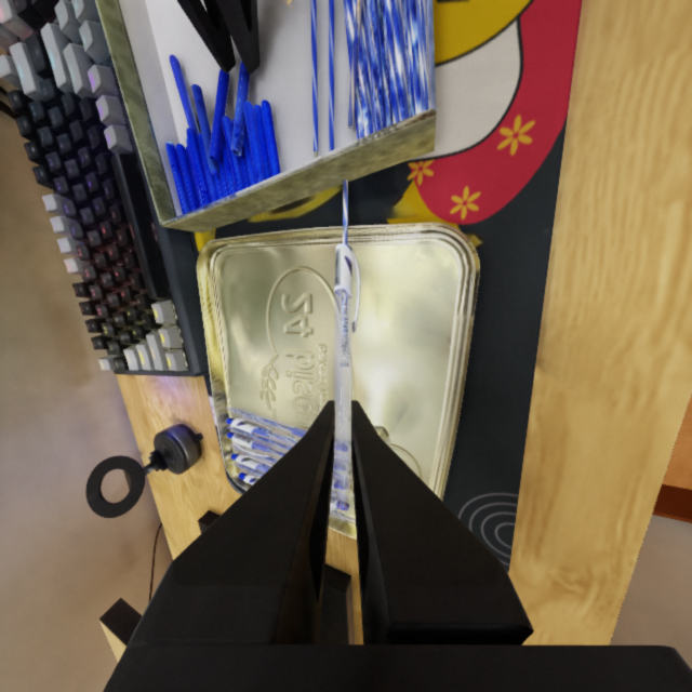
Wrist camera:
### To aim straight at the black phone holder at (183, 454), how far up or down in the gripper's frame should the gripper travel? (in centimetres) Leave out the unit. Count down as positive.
+16.1

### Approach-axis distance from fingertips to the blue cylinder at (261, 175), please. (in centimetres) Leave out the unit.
11.1

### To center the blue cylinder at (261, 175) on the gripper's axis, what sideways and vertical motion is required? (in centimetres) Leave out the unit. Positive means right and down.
-5.8, -11.0

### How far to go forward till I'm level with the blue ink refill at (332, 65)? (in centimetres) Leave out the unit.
11.2

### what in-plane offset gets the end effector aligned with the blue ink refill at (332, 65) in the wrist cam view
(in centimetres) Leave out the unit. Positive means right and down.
-0.7, -16.2

